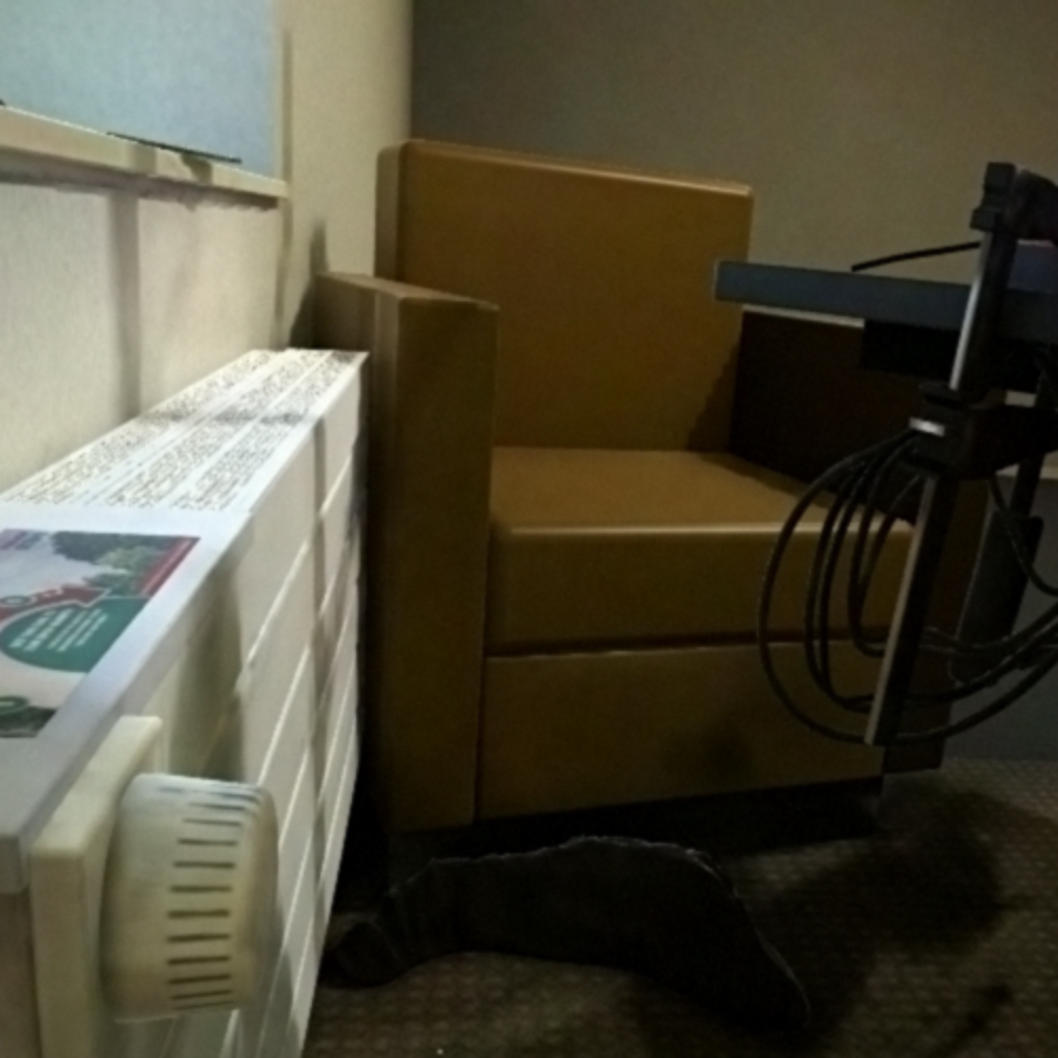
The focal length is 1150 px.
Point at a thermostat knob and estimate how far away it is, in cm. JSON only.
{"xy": [167, 934], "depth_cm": 27.7}
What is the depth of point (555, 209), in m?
1.663
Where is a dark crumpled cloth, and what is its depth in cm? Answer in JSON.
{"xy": [698, 911], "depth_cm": 122.2}
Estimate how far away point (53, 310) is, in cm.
62.2
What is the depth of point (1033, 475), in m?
0.551
